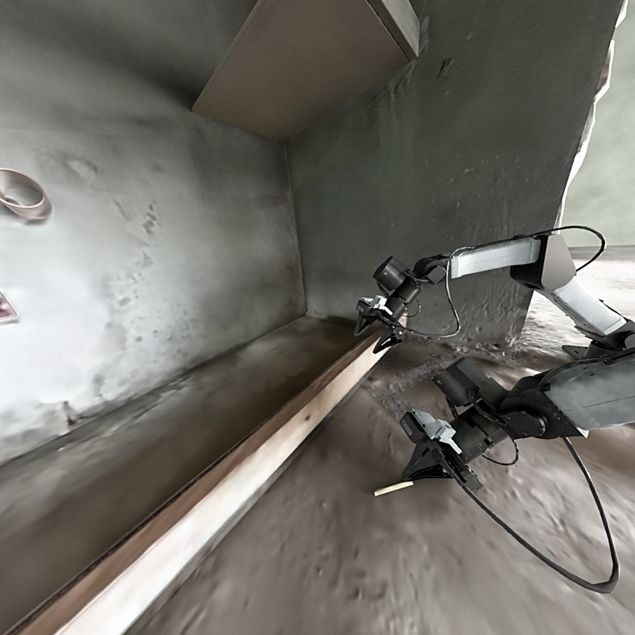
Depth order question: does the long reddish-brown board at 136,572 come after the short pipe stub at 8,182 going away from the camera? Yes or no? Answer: No.
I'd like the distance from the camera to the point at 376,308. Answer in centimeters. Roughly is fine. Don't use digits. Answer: Forty-eight centimetres.
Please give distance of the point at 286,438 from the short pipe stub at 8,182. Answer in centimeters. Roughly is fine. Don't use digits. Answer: Seventy-eight centimetres.
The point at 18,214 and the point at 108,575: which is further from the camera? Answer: The point at 18,214.
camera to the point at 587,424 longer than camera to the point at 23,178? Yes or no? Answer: No.
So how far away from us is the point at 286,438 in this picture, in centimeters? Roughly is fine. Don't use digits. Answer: Thirty-nine centimetres.
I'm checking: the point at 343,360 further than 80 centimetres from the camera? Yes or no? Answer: No.
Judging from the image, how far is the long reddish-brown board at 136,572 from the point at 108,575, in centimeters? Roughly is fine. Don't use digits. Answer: Three centimetres.
